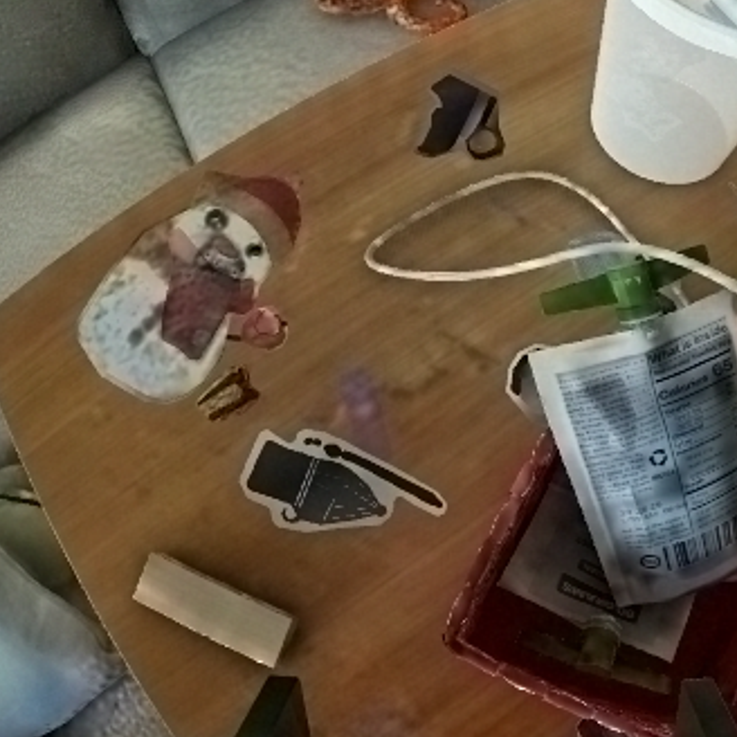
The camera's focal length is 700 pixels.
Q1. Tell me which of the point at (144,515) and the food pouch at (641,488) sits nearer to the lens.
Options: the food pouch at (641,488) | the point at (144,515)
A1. the food pouch at (641,488)

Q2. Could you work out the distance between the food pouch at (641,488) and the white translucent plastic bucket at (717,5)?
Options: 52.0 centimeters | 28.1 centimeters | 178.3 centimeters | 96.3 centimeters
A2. 28.1 centimeters

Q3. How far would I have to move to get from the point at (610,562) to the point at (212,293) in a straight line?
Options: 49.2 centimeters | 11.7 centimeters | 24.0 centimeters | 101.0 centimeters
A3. 24.0 centimeters

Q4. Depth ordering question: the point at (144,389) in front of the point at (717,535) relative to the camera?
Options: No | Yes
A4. No

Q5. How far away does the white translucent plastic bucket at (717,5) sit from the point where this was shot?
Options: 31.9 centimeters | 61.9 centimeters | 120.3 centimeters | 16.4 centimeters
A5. 31.9 centimeters

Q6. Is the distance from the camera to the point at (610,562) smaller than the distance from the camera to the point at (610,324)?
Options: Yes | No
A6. Yes

